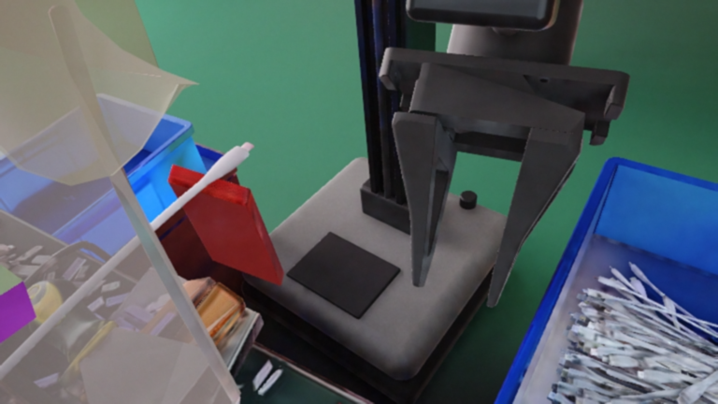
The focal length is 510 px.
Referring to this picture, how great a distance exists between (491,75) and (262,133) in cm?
167.1

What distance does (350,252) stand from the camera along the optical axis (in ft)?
3.644

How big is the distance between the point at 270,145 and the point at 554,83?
1.610m

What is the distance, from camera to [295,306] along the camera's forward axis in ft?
3.480

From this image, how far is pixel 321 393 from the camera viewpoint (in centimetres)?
31.3

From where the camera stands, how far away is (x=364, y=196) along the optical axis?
3.805ft

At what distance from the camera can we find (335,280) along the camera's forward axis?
1.060 metres

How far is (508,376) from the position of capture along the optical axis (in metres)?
0.461

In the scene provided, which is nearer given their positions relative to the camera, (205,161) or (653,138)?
(205,161)

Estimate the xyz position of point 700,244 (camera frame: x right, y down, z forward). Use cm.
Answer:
(44.6, 5.6, 66.0)

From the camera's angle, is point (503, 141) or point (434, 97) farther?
point (503, 141)

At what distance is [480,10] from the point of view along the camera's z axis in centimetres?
14.2

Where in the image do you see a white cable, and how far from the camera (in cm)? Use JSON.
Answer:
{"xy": [243, 151], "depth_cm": 32.2}

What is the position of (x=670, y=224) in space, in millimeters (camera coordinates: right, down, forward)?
(411, 30, 667)

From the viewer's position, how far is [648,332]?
55.2 centimetres

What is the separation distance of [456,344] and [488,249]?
0.234 m

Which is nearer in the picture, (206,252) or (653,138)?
(206,252)

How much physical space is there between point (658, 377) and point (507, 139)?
1.413ft
